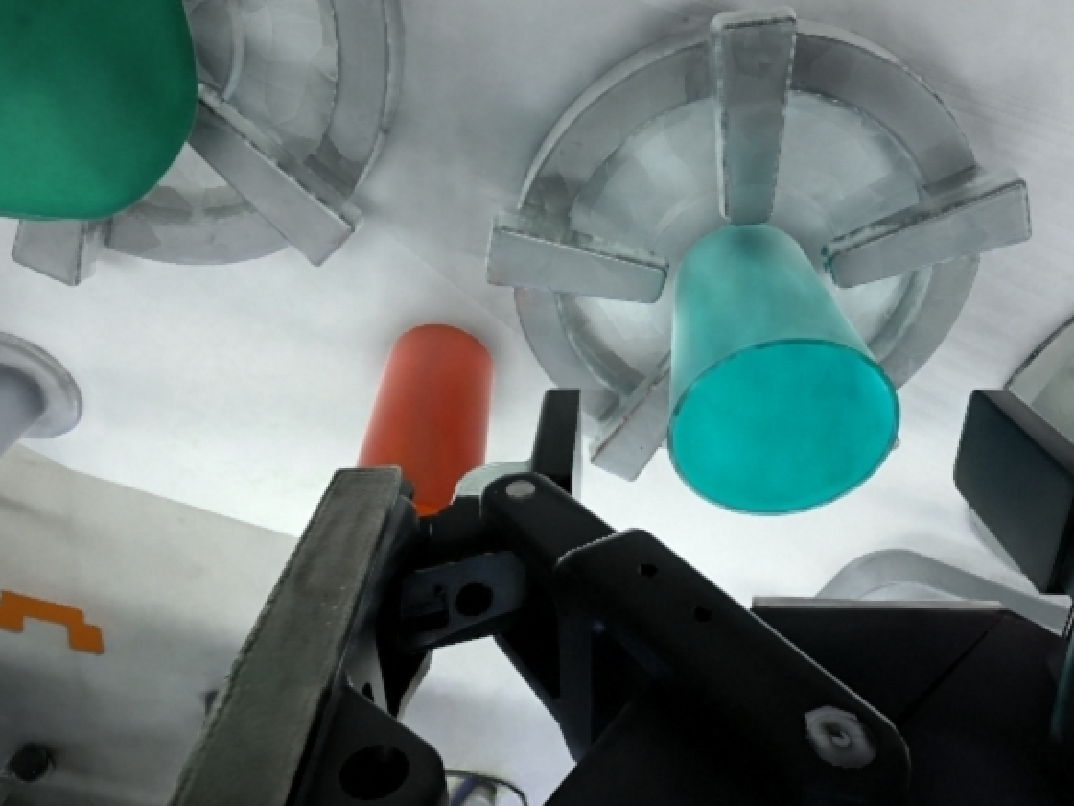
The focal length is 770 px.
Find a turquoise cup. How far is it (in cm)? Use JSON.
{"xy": [779, 363], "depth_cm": 21.4}
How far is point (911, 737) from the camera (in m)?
0.075
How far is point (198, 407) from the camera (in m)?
0.270
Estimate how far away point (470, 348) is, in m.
0.240
